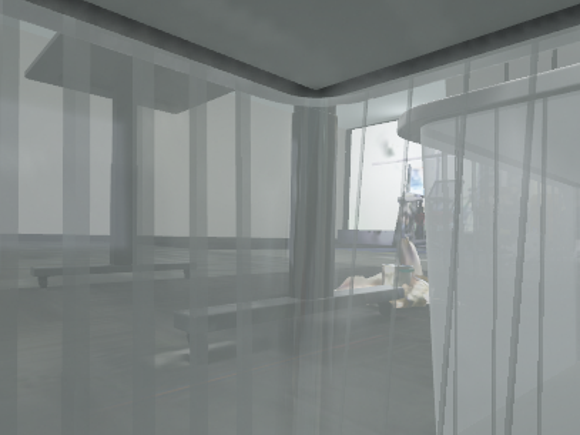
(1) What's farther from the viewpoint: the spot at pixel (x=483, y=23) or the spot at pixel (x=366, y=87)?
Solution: spot at pixel (x=366, y=87)
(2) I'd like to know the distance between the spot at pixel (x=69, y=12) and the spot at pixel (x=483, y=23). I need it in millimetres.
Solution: 196
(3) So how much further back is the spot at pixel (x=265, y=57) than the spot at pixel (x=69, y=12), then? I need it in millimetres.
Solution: 55
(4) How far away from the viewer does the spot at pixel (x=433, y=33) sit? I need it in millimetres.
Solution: 215
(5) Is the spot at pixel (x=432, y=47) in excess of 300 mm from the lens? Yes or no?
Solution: No.
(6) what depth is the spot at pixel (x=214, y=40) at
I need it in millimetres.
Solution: 226
